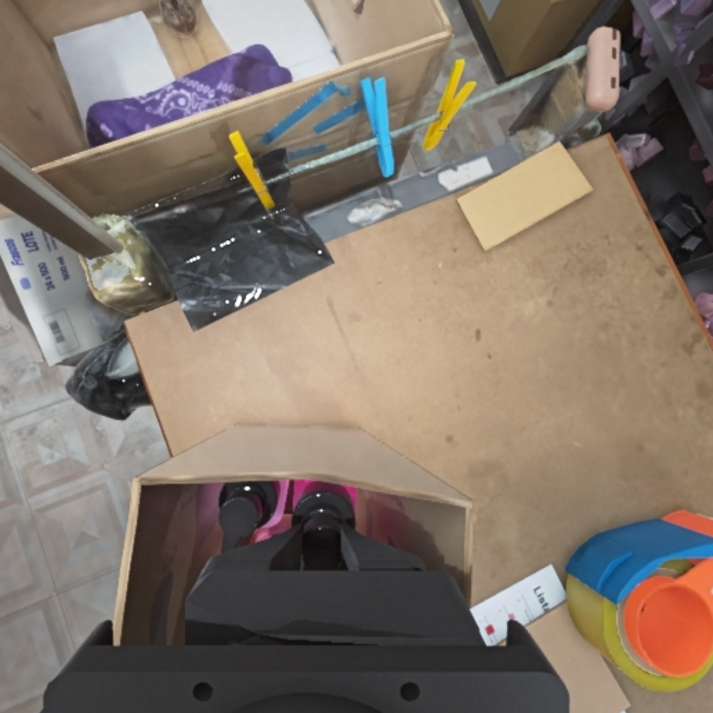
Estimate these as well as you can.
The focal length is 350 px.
Quick check: the beige rectangular card @ (489, 223) wider than 3 cm? (Y/N)

Y.

From this vantage point, how far off is the beige rectangular card @ (489, 223), in centimetres? Tell me briefly.

The distance from the camera to the beige rectangular card @ (489, 223) is 38.0 cm.

